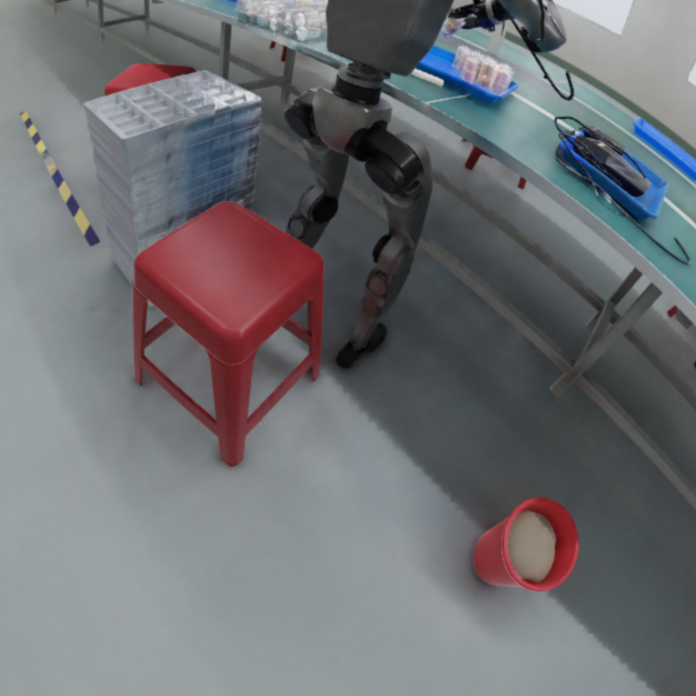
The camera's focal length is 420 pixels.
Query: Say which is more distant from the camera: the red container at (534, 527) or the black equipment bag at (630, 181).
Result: I think the red container.
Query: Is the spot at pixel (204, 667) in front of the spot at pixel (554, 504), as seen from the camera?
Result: yes
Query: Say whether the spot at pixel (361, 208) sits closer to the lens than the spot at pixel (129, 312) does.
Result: no
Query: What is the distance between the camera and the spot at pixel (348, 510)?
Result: It's roughly 99.9cm from the lens.
